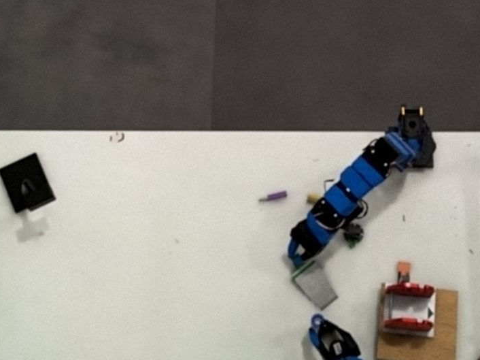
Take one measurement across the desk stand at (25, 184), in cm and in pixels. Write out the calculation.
Physical size: about 8.5 cm
Edges: (7, 193), (46, 176)
Apparent size = sqrt((46 - 7)^2 + (193 - 176)^2) = 43 px
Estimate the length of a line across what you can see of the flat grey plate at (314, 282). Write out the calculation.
Physical size: about 11.9 cm
Edges: (293, 255), (331, 303)
Apparent size = sqrt((331 - 293)^2 + (303 - 255)^2) = 61 px
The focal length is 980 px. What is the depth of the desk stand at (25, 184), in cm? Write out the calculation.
Distance = focal length * physical size / apparent size = 980 * 8.5 / 43 = 193.7 cm
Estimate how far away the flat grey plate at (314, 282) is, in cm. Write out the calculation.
Distance = focal length * physical size / apparent size = 980 * 11.9 / 61 = 191.2 cm
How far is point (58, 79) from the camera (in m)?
2.95
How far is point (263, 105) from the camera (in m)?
2.91
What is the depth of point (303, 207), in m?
2.03
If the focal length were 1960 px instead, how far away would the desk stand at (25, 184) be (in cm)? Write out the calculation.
Distance = focal length * physical size / apparent size = 1960 * 8.5 / 43 = 387.4 cm
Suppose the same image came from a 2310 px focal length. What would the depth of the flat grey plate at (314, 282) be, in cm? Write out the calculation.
Distance = focal length * physical size / apparent size = 2310 * 11.9 / 61 = 450.6 cm
